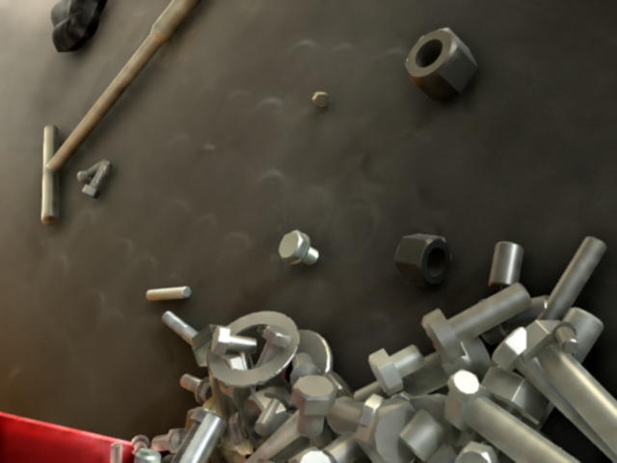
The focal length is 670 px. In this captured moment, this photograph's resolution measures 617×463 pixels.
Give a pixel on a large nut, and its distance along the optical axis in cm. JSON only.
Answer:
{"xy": [434, 59], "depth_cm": 21.4}

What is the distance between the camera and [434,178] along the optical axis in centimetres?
20.3

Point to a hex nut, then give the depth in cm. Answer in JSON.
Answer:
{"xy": [424, 269], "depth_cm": 17.8}

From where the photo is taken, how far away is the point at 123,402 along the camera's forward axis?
27.4 cm

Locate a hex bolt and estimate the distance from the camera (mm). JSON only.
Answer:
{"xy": [293, 243], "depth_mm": 218}

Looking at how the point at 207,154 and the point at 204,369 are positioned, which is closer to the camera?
the point at 204,369

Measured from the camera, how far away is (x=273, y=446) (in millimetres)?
179

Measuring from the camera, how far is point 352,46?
0.26m

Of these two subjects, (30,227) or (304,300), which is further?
(30,227)

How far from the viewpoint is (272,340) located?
18.9cm

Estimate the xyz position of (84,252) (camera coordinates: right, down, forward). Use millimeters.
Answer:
(-121, 11, 360)

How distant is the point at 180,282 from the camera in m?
0.28

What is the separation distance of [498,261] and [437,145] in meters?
0.05

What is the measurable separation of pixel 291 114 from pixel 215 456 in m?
0.14

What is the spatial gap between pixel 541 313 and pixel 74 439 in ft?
0.49

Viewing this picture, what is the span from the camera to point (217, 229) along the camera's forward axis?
0.28 meters

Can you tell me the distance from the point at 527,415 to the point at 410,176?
0.299 ft

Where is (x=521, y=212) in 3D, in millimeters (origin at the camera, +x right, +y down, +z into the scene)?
(56, -5, 176)

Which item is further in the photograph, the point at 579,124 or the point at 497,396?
the point at 579,124

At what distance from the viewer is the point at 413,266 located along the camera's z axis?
0.18 meters
